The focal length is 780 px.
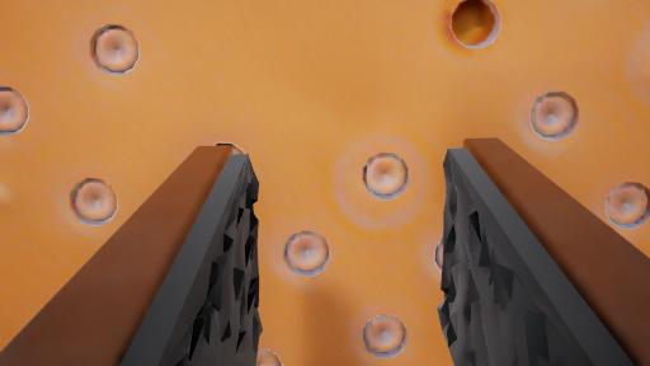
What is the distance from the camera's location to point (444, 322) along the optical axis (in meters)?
0.09

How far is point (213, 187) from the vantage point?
0.238 feet

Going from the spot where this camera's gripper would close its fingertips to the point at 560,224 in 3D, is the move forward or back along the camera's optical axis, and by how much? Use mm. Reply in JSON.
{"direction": "back", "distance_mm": 32}

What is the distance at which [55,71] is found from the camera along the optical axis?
117 millimetres

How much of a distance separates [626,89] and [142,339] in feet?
0.32

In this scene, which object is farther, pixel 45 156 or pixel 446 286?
pixel 45 156

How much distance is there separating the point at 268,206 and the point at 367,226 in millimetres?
16

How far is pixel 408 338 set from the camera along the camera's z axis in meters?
0.13

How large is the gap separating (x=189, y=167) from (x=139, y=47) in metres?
0.05

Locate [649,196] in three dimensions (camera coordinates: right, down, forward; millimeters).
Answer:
(51, 2, 123)

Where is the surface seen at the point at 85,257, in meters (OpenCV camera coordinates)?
(-0.038, 0.012, 0.123)

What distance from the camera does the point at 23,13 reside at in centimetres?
11.5

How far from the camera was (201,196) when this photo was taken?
2.67 inches

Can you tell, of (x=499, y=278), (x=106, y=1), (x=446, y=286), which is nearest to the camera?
(x=499, y=278)

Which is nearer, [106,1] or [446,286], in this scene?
[446,286]

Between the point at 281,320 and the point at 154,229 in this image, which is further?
the point at 281,320

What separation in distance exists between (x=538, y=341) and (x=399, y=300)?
78mm

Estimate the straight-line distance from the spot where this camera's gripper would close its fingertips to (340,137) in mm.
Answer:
33

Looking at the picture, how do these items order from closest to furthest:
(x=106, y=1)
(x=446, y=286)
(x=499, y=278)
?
(x=499, y=278), (x=446, y=286), (x=106, y=1)

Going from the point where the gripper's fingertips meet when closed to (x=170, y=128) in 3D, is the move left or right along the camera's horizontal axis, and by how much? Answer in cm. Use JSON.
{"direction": "left", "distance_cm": 2.6}

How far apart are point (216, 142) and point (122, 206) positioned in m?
0.02

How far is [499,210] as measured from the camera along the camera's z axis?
0.06 m

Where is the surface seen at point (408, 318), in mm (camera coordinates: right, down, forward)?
(13, 22, 126)

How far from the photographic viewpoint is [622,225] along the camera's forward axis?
12.5 cm

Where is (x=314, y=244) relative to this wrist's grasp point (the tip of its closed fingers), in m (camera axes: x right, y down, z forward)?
(-0.005, 0.003, 0.035)

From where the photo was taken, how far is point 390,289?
125 mm
